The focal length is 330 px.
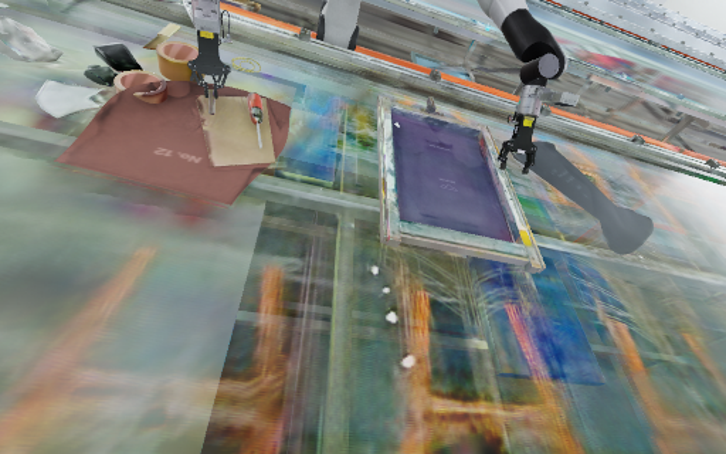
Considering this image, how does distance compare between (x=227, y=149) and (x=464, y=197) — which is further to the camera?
(x=464, y=197)

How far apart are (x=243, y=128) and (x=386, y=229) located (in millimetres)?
429

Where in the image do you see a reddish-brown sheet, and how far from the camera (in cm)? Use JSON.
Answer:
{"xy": [151, 142], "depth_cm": 69.2}

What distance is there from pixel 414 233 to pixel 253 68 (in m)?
0.70

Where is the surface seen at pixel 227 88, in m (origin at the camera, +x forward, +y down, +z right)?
(0.884, -0.369, -0.362)

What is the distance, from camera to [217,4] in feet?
2.35

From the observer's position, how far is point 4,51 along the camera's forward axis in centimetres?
70.8

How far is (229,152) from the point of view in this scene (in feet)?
2.42

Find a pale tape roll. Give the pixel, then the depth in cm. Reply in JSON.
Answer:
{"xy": [124, 84], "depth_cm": 73.9}

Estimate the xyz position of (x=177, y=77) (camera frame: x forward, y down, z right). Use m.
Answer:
(0.833, -0.376, -0.466)

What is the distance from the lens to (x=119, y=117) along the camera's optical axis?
678 millimetres

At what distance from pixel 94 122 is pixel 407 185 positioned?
67.4cm

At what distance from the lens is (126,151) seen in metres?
0.66

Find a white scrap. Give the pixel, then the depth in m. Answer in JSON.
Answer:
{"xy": [51, 97], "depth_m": 0.691}

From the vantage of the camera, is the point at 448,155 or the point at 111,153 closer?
the point at 111,153

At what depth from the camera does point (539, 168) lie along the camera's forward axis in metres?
1.11

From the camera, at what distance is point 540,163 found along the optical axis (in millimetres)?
1133

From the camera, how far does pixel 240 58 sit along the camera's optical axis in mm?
994

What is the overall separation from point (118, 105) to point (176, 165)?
17.3 cm

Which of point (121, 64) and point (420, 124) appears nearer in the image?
point (121, 64)
